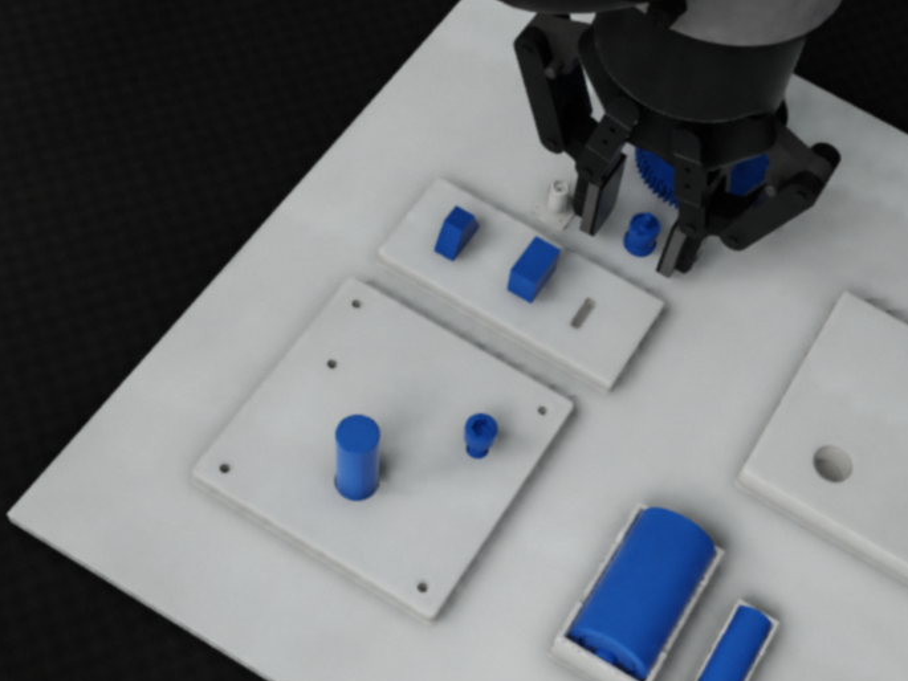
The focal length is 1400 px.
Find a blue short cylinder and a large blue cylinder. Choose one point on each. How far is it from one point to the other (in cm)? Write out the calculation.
Blue short cylinder: at (355, 476), depth ≈ 52.7 cm
Large blue cylinder: at (646, 606), depth ≈ 51.6 cm
Difference in the image plane ≈ 11.8 cm
Depth difference = 52.7 − 51.6 = 1.1 cm
Distance = √(difference in the image plane² + depth difference²) = √(11.8² + 1.1²) = 11.9 cm
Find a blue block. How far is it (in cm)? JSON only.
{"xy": [542, 259], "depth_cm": 59.1}
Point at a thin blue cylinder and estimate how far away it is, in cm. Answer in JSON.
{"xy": [720, 669], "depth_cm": 52.8}
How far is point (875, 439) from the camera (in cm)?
58.8
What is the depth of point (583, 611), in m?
0.522
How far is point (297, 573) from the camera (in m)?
0.536
